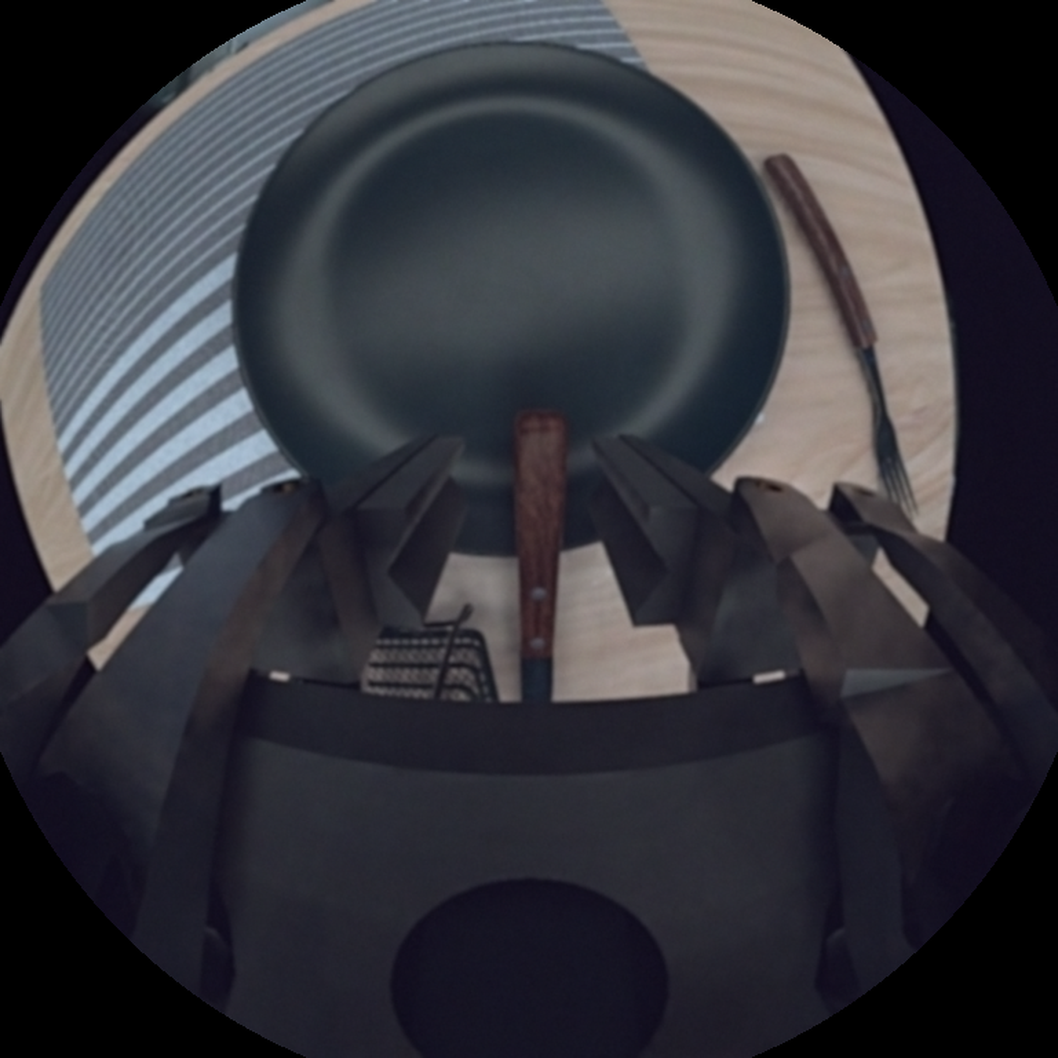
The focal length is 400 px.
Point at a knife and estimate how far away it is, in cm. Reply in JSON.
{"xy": [542, 495], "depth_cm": 11.5}
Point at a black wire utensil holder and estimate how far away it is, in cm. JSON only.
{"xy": [441, 675], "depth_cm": 12.4}
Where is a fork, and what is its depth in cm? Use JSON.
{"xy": [846, 294], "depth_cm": 11.4}
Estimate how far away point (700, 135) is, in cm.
8.5
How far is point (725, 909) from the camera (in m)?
0.009
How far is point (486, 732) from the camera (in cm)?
1.9
